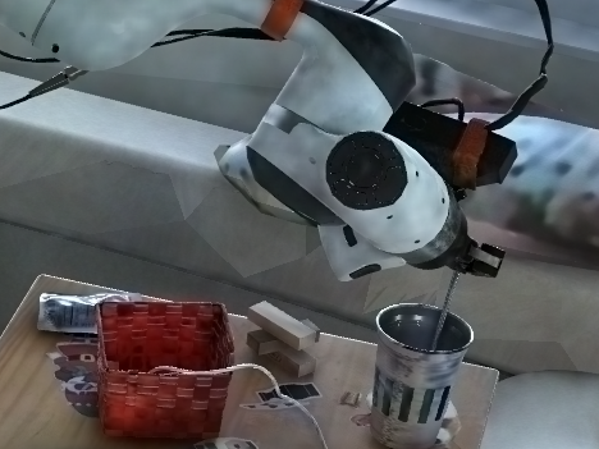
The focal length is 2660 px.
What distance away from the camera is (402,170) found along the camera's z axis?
7.531 feet

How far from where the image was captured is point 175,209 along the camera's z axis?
12.587ft

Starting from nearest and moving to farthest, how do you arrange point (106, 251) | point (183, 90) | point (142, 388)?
point (142, 388), point (106, 251), point (183, 90)

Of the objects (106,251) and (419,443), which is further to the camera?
(106,251)

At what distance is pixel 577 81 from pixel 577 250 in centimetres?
46.0

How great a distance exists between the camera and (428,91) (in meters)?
3.89

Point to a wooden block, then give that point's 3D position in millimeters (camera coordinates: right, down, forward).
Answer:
(297,330), at (-2, 109, 2726)

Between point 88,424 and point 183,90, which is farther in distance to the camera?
point 183,90

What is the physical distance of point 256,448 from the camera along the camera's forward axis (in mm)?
2607

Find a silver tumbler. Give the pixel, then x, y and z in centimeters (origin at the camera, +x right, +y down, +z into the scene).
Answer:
(406, 338), at (10.6, 11.3, 265.5)

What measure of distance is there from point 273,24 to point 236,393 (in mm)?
472

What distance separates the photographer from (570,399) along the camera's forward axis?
351.9cm

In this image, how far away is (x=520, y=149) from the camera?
3.69 meters

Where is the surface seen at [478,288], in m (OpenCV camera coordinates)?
(0.245, 0.088, 3.669)

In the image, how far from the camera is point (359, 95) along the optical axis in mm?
2357

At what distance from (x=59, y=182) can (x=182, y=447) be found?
1303 millimetres

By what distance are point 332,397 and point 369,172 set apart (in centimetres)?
46.7

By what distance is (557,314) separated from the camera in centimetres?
360.3

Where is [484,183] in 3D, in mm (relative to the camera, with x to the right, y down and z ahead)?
(170, -38, 2457)
